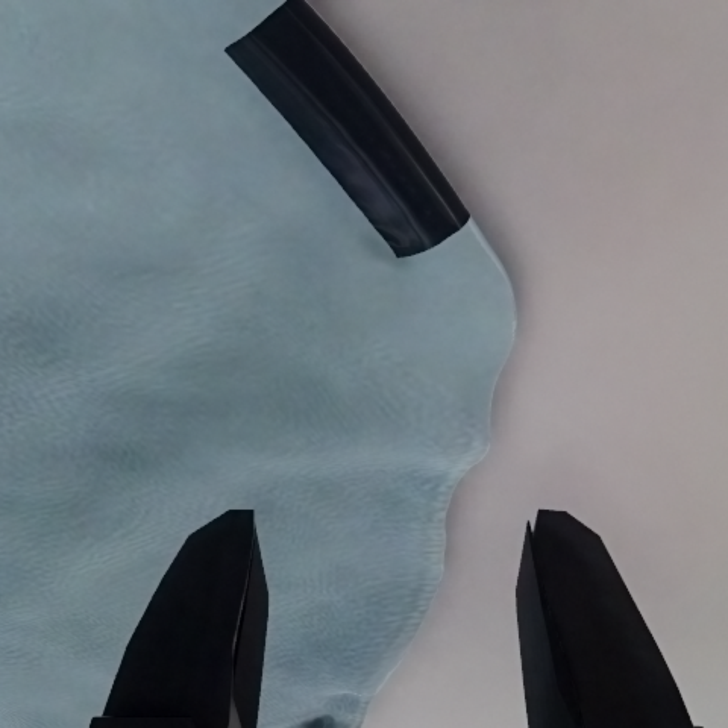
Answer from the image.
Tell me the distance from the camera to the spot at pixel (436, 372). Report lengths in inches. Format: JSON
Answer:
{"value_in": 6.0}
For this image, determine the depth of the spot at pixel (193, 114). Report lengths in inches. Format: JSON
Answer:
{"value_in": 5.0}
Tell me how much farther the gripper must advance to line up with the spot at pixel (12, 14). Report lengths in inches. Format: JSON
Answer:
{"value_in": 1.6}
lateral delta fingertips to the spot at pixel (12, 14)
Report lengths in inches. Format: JSON Positive means right.
Answer:
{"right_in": -2.3}
